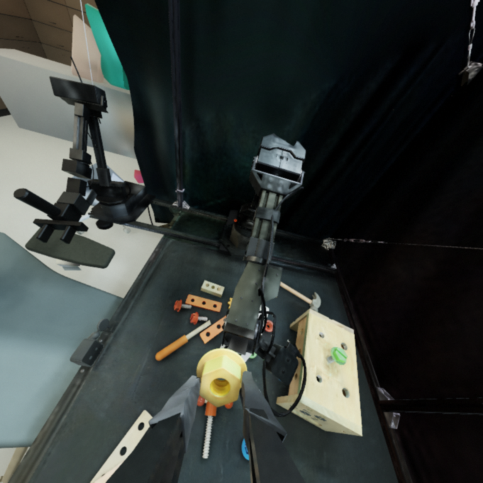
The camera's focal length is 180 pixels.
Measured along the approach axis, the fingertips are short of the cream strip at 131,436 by 8 in.
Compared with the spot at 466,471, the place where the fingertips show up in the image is higher.
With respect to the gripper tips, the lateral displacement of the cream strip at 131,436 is 8 in left.
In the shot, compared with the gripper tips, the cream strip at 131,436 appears lower.
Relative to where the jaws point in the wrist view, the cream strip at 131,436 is 12 in down.
